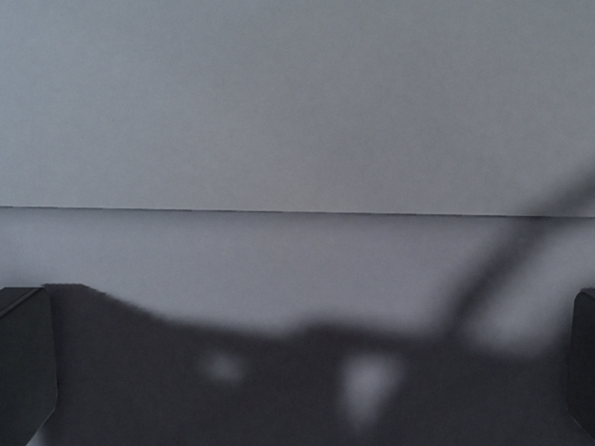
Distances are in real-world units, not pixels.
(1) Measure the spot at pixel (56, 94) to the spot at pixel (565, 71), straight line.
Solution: 78 millimeters.
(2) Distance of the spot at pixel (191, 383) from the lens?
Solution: 107 millimeters.
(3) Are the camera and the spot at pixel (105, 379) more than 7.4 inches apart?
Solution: No.
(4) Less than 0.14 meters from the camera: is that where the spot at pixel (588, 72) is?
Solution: Yes.
